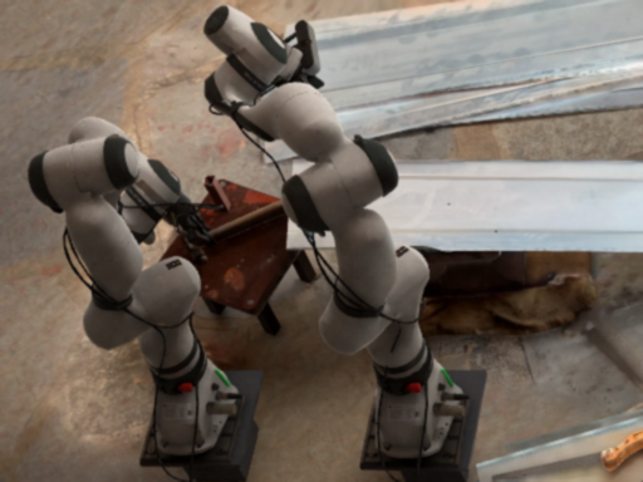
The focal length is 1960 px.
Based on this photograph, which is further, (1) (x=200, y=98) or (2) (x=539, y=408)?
(1) (x=200, y=98)

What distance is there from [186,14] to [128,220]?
1.303m

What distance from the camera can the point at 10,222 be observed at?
500.0 centimetres

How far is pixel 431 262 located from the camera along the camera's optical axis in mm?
4284

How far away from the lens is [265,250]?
4.407m

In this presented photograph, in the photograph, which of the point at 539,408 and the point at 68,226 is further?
the point at 539,408

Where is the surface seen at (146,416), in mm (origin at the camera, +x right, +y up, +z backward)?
(-401, -401, -4470)

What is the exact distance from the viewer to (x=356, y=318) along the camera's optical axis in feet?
12.145

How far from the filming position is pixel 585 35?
4.771 meters

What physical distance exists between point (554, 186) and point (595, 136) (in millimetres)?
352

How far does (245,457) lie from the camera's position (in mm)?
4253

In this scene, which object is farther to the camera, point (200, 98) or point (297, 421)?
point (200, 98)

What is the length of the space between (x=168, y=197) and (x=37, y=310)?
778mm

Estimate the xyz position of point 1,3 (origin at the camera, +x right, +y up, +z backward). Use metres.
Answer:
(-0.911, 0.678, -5.571)

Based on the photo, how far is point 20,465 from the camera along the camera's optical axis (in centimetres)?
449.2

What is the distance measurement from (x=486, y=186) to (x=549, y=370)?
429 millimetres

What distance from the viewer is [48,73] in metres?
5.319
